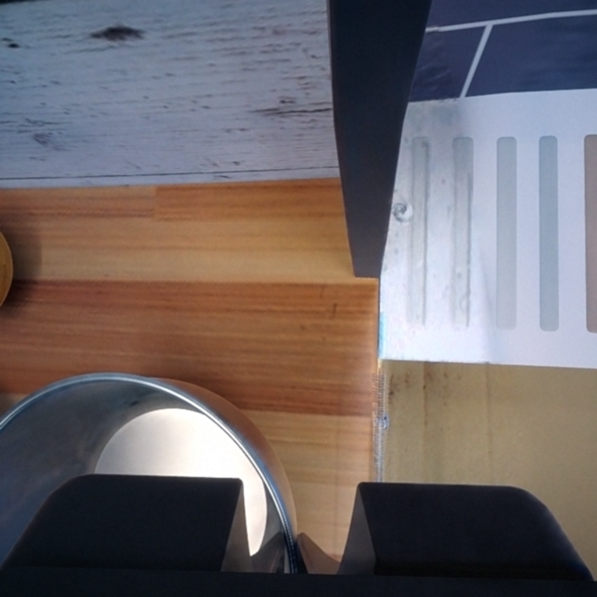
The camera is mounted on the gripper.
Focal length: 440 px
The image puts the surface at (43, 245) at a depth of 227 millimetres.
The surface at (361, 350) sits 196 millimetres from the camera.
The estimated depth of the surface at (347, 276) from the camera is 200 millimetres.
Along the camera's viewing axis, the surface at (102, 263) is 220 millimetres out.
The surface at (320, 474) has a depth from the camera of 195 millimetres.
